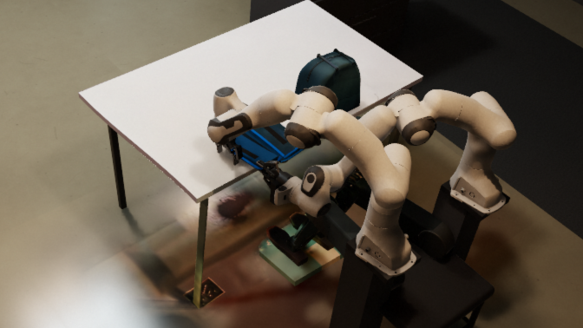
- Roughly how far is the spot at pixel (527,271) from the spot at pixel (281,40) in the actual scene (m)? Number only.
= 1.62
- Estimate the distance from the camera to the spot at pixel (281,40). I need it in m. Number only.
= 3.55
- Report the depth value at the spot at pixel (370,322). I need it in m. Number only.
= 2.89
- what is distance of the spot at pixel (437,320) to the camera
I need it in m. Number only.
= 2.82
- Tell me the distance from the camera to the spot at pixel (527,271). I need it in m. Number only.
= 3.63
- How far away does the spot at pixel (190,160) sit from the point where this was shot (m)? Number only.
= 2.90
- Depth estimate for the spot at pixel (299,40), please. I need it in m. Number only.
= 3.57
